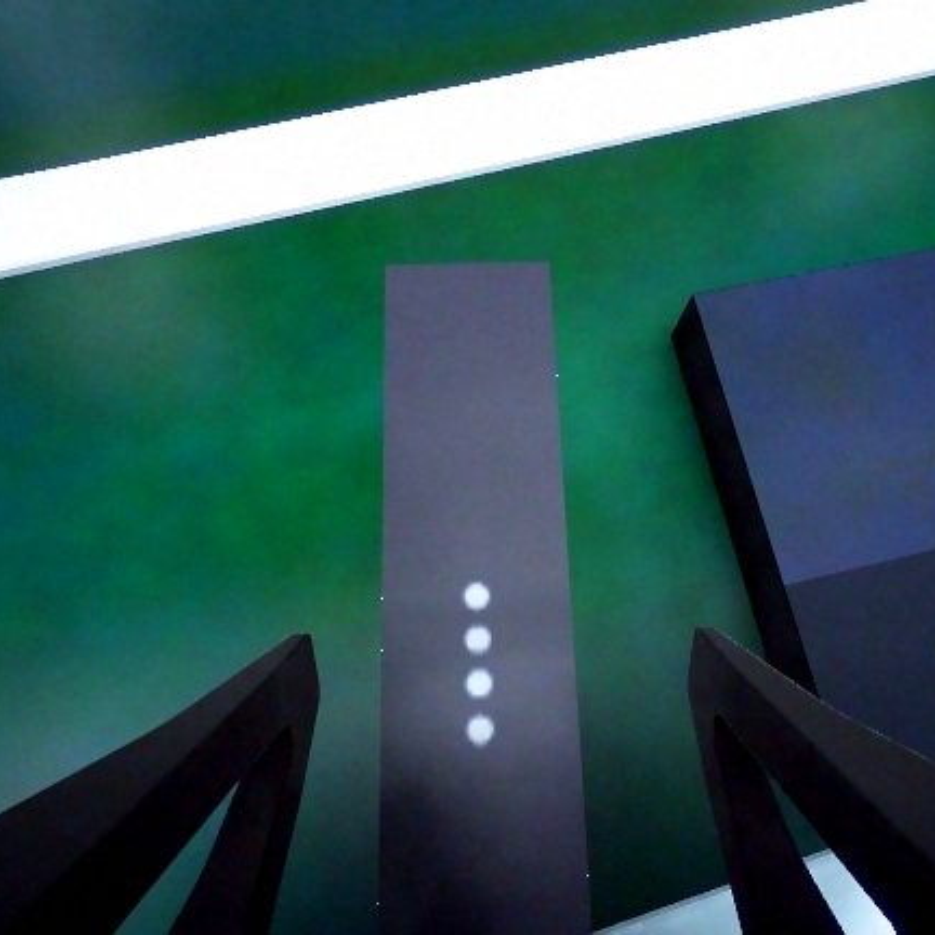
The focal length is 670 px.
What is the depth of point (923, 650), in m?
0.20
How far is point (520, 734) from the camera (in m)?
0.12
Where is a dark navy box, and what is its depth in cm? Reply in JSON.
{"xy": [856, 529], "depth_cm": 21.3}
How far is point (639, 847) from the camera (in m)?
0.22
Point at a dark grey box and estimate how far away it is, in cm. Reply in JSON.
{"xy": [507, 717], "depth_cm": 11.9}
